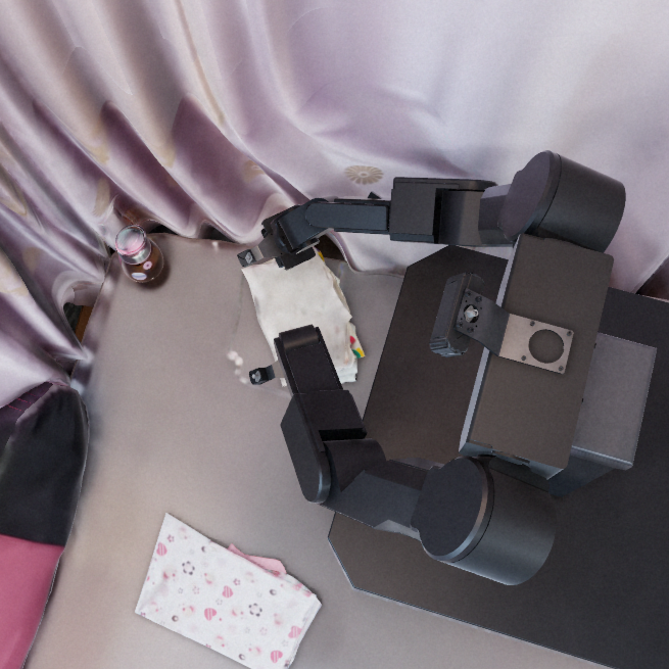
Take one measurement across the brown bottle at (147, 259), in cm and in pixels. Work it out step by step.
Actual size ≈ 8.1 cm
Endpoints: (125, 273), (161, 252)
Apparent size = sqrt((161 - 125)^2 + (273 - 252)^2) = 42 px
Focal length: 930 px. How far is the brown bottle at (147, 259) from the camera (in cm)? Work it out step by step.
Depth = focal length * actual size / apparent size = 930 * 8.1 / 42 = 179.4 cm
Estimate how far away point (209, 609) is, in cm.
168.6
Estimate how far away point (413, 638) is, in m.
1.672
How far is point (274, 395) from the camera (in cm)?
180.6
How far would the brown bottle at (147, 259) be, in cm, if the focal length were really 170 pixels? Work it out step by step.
Depth = focal length * actual size / apparent size = 170 * 8.1 / 42 = 32.8 cm
